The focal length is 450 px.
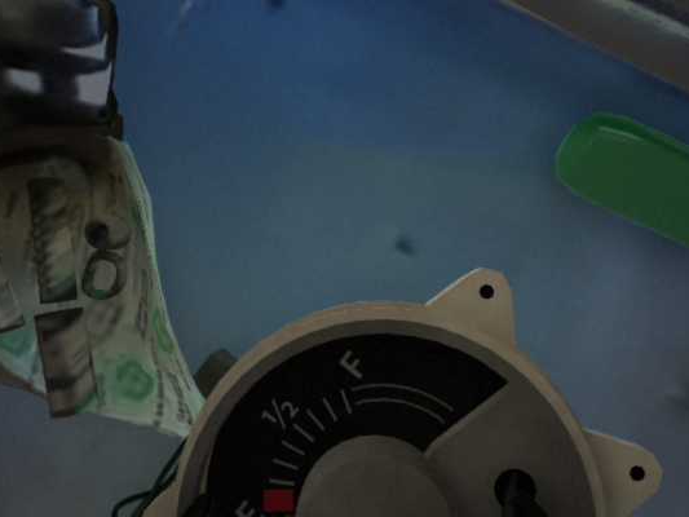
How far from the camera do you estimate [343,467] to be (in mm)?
91

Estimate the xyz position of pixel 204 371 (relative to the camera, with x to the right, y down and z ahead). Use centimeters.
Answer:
(-4.1, 3.3, 13.1)

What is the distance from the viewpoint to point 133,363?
0.465 ft

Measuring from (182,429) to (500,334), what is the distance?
10.2 cm

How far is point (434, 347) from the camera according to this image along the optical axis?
109 millimetres

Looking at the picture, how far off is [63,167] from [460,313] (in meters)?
0.130

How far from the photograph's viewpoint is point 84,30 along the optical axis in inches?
4.33

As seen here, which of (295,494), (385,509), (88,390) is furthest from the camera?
(88,390)

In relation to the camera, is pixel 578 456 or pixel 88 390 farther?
pixel 88 390

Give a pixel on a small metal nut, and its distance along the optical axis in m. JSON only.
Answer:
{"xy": [96, 235], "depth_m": 0.138}

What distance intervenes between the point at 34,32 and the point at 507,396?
13.5cm

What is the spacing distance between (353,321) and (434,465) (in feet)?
0.114

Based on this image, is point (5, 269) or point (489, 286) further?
point (5, 269)

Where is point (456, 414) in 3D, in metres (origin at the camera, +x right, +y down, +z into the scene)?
(0.027, 0.037, 0.108)

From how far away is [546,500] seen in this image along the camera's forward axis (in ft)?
0.308

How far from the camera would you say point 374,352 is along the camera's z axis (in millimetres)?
110

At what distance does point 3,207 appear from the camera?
0.475 feet

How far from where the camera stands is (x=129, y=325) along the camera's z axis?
143mm

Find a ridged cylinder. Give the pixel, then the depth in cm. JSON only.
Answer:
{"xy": [53, 213], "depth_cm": 13.7}
